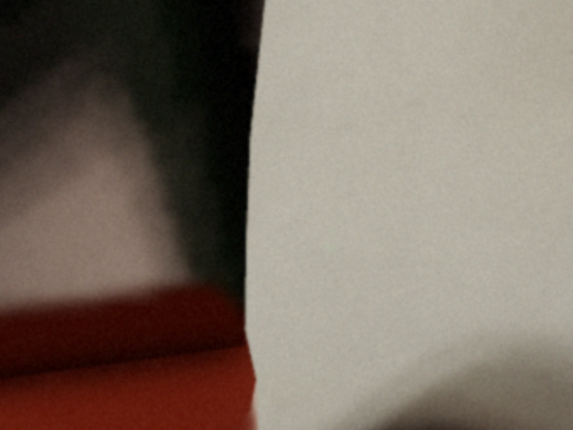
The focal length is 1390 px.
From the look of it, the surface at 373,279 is 9.6 inches from the camera.
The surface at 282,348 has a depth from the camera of 9.9 inches.
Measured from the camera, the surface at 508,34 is 8.3 inches away.
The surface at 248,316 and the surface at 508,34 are 2.7 inches apart.
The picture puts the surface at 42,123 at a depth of 3.1 inches.
